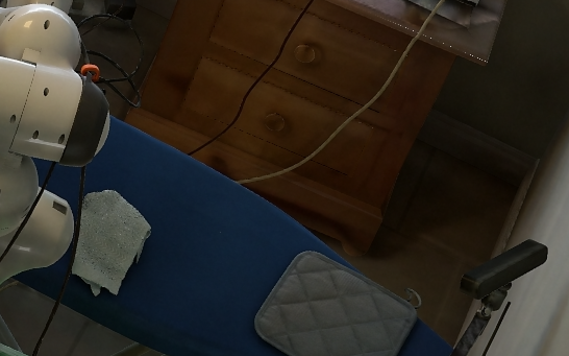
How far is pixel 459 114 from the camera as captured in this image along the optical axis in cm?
539.5

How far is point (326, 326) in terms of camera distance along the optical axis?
3754 millimetres

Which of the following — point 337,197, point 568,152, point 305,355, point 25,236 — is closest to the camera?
point 25,236

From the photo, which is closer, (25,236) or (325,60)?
(25,236)

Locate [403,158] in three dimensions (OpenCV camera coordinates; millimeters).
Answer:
(240, -40, 4956)

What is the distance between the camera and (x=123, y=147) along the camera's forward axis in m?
3.890

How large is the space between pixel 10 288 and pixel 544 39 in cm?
124.8

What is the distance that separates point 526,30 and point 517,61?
8.6 centimetres

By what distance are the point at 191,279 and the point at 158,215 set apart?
0.127 metres

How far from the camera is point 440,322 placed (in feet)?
16.768

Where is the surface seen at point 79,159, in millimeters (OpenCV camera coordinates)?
(-253, -23, 3048)

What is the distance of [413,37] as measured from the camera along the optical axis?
4.754m

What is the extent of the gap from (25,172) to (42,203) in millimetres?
254

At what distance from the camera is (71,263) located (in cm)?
319.7

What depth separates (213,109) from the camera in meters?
5.000

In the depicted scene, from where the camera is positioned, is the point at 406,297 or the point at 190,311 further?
the point at 406,297

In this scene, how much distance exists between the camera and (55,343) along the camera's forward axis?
476.9 cm
